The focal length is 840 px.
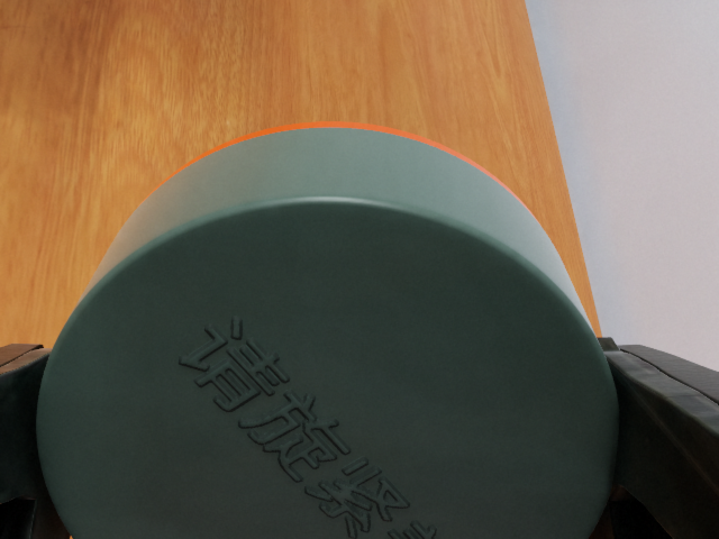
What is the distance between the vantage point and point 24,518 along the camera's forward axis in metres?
0.07

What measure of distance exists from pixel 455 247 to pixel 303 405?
1.9cm

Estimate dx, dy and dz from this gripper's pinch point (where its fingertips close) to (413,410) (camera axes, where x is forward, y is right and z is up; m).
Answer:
(-0.013, 0.007, 0.002)

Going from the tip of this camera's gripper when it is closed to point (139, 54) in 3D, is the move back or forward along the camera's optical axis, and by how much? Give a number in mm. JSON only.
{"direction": "forward", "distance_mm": 313}

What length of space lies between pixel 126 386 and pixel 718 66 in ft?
2.08

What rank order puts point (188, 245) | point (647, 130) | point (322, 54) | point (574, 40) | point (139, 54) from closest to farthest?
point (188, 245) < point (139, 54) < point (322, 54) < point (647, 130) < point (574, 40)

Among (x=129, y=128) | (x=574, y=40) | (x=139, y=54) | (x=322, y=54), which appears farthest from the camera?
(x=574, y=40)

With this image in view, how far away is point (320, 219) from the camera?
2.46 inches

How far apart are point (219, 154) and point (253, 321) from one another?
1.8 cm

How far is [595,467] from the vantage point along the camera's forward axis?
0.240 feet

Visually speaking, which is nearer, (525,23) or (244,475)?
(244,475)

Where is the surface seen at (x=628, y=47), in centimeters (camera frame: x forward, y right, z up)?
(68.8, 22.0, 18.1)

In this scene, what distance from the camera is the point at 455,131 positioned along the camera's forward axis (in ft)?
1.87

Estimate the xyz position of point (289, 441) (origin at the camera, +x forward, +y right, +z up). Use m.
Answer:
(0.072, -0.006, -0.015)

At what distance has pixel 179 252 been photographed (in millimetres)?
64

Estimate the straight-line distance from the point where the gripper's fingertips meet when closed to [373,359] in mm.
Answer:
17

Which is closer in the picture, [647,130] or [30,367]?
[30,367]

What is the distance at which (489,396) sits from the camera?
2.75 inches

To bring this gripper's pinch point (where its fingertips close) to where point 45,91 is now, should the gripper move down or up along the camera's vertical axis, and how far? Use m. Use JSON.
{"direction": "up", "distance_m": 0.087}

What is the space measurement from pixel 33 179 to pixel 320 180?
0.29 meters

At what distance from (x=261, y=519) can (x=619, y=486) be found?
0.03 meters

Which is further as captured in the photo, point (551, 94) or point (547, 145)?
point (551, 94)

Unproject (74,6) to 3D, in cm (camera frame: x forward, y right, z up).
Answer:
(38.2, -12.9, 11.9)

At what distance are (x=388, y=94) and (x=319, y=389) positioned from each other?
479 millimetres

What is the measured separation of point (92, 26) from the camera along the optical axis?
15.11 inches

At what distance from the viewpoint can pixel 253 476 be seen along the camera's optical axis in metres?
0.07

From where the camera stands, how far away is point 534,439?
72 mm
